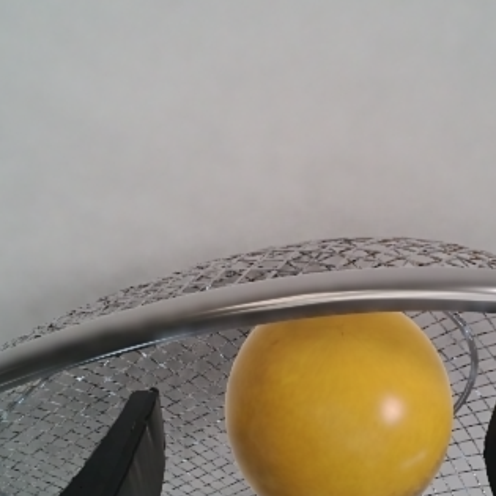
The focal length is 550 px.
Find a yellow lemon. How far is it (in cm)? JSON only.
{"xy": [377, 443], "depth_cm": 11.5}
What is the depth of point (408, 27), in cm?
12.2
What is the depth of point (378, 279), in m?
0.082
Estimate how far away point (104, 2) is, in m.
0.117
